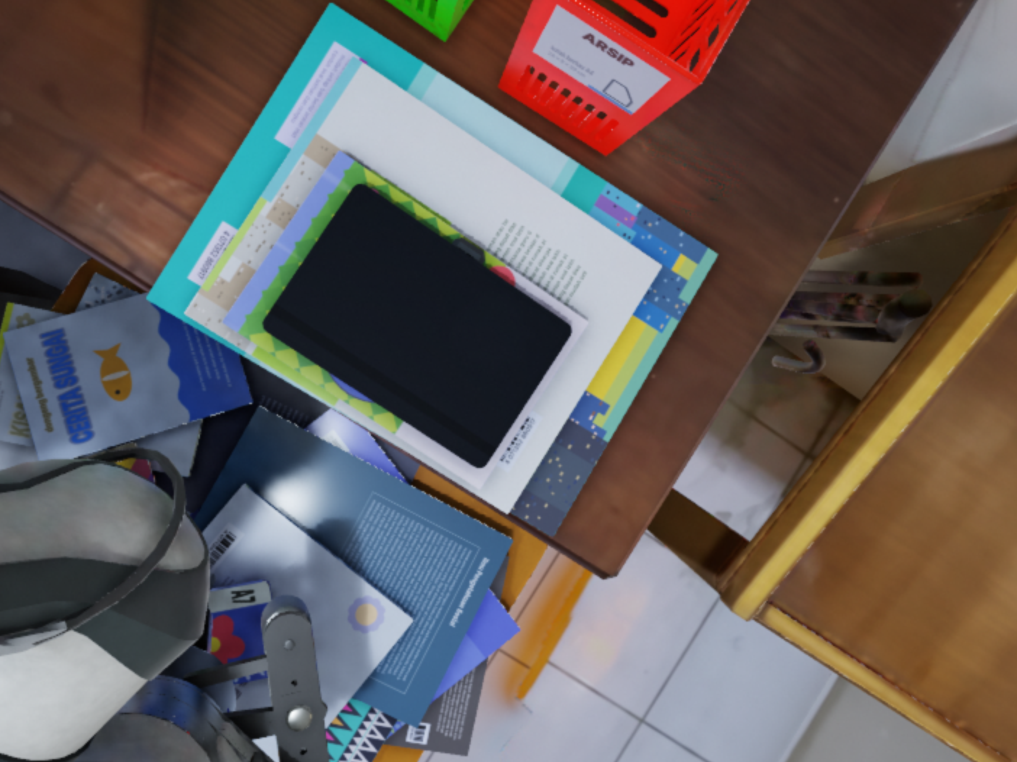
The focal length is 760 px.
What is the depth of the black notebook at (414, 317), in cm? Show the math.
Actual size: about 14.1 cm
Edges: (310, 249), (532, 394)
Size in the image = sqrt((532 - 310)^2 + (394 - 249)^2) = 265 px
Distance from the camera = focal length * actual size / size in the image = 760 * 14.1 / 265 = 40.4 cm
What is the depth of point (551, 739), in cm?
138.3
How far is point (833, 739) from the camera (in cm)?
135.2
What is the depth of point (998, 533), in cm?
52.1
